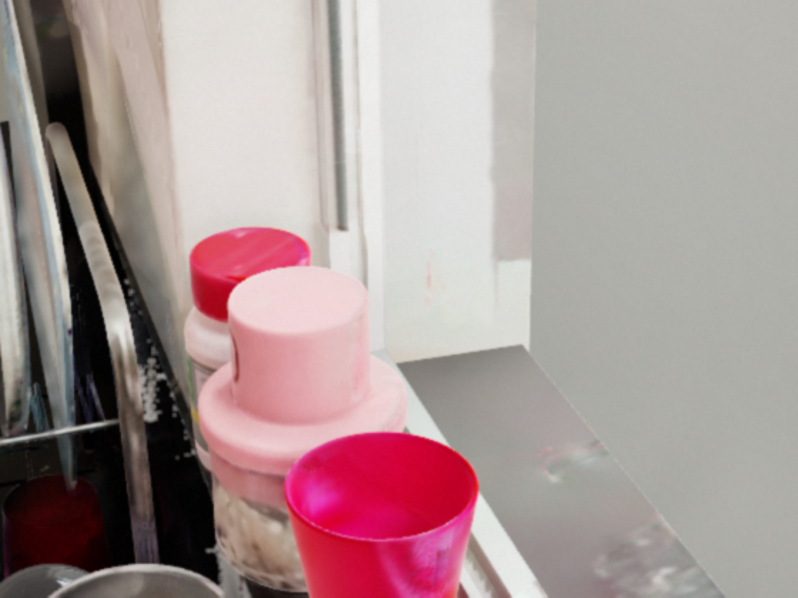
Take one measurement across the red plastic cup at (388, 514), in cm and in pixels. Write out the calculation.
Real size ≈ 6.7 cm
Opposite edges: (289, 514), (474, 514)
Size in the image = 474 - 289 = 185 px
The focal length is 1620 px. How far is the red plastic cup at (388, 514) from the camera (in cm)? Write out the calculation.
Depth = focal length · real size / size in the image = 1620 · 6.7 / 185 = 58.7 cm
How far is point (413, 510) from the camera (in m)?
0.636
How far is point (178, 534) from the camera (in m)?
0.914
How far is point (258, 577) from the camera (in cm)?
68.5
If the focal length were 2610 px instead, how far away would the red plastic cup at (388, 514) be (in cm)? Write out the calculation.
Depth = focal length · real size / size in the image = 2610 · 6.7 / 185 = 94.5 cm
